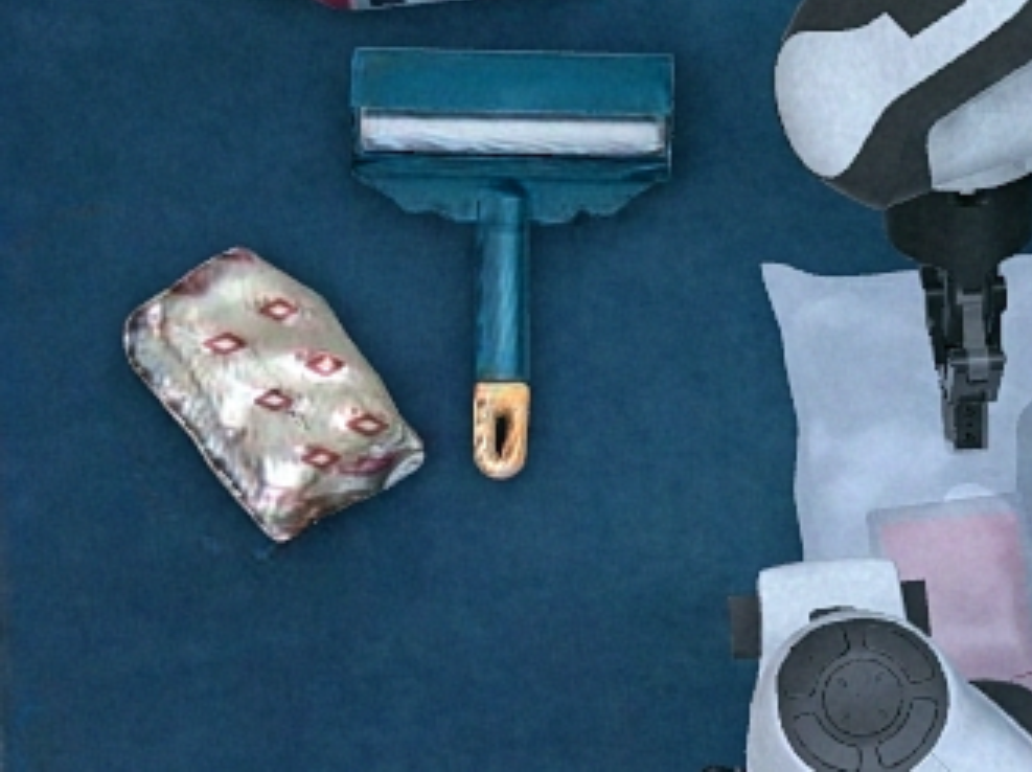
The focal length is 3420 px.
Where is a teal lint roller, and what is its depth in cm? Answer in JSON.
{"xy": [443, 127], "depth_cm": 178.4}
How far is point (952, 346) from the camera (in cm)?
168.7
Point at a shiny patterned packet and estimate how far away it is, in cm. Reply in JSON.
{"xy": [265, 353], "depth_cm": 175.4}
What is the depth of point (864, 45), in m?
1.435
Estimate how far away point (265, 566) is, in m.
1.754
